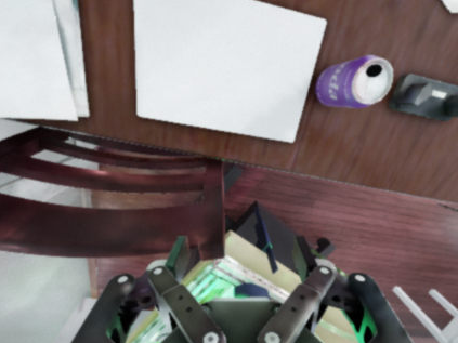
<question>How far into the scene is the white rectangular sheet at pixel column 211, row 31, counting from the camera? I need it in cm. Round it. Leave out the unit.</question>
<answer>33</answer>
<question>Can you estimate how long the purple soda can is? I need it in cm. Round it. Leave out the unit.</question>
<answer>12</answer>
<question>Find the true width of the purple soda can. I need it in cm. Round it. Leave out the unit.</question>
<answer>7</answer>
